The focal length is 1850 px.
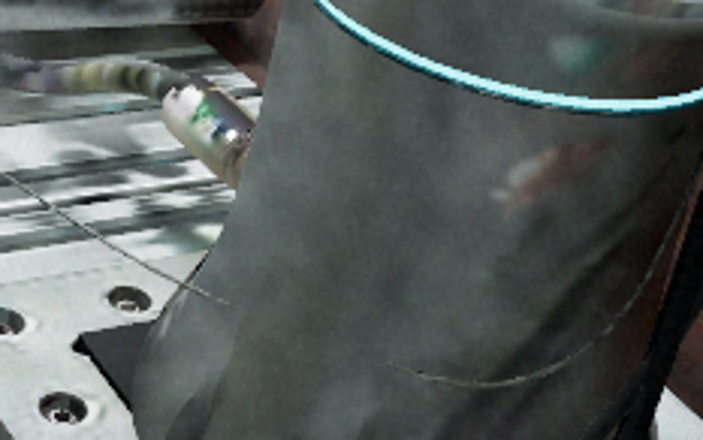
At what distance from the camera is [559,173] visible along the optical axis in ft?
1.516

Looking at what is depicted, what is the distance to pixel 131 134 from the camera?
2.424ft

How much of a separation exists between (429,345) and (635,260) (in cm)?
5.9

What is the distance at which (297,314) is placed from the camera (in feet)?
1.642

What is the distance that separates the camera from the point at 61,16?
0.758 metres

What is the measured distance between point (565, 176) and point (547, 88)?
0.086 feet

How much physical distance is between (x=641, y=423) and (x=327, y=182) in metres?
0.100

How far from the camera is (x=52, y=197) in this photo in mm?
686

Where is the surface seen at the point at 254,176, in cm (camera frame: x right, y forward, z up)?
(-2.7, 51.4, 1.2)

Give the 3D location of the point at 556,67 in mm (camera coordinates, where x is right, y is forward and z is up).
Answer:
(49, 445, 37)

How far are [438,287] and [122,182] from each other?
10.01 inches

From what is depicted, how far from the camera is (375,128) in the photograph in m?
0.467

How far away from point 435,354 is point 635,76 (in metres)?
0.092

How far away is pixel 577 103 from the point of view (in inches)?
17.80

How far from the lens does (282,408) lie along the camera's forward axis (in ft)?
1.663

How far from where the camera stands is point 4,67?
2.416 feet

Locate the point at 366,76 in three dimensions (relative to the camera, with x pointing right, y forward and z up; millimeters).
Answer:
(4, 463, 36)
